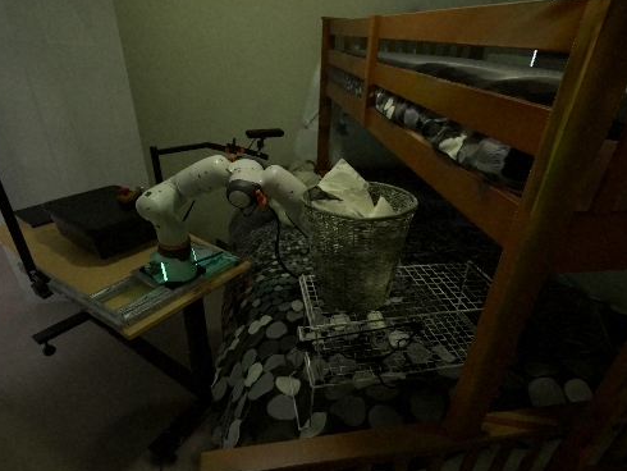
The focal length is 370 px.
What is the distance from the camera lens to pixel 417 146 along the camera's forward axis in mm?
1040

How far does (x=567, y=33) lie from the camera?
52.7 cm

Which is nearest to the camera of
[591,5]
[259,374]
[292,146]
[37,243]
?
[591,5]

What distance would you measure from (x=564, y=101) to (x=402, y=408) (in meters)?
0.883

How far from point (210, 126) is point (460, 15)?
2017 millimetres

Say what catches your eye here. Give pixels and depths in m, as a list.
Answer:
- basket (319, 260): 0.880 m

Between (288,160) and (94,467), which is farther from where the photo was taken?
(288,160)

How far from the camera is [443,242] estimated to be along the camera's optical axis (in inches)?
80.77

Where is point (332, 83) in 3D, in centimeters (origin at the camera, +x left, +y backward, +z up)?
(-11.4, -220.8, 88.3)

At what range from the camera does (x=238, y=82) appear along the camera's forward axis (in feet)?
8.021

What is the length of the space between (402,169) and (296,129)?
2.667 ft

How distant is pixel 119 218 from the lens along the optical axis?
1659 millimetres

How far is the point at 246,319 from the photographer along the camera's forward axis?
1.520 meters

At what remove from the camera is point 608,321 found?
4.648 ft

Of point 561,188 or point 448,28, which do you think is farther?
point 448,28

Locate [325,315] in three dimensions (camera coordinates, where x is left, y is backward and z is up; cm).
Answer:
(-5.0, -144.7, -31.8)

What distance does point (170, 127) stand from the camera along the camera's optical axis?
8.255ft

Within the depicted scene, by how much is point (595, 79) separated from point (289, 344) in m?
1.117
